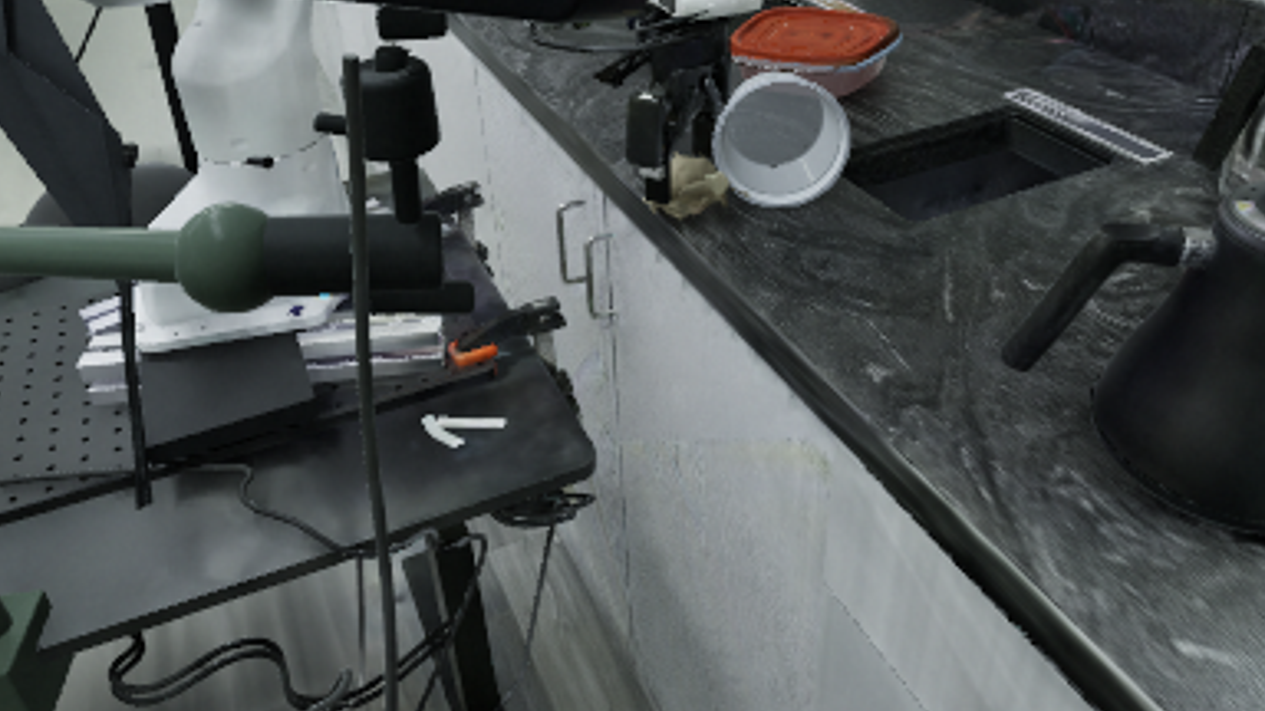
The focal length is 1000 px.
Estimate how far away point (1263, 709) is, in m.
0.46
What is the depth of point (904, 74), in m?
1.11
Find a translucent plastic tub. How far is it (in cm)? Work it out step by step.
Position in the image: (772, 116)
Endpoints: (722, 112), (839, 171)
Apparent span = sqrt((839 - 722)**2 + (171 - 112)**2) = 131 px
Real span ~ 11.7 cm
Depth = focal length * real span / apparent span = 1000 * 11.7 / 131 = 89.3 cm
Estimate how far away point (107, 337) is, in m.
0.88
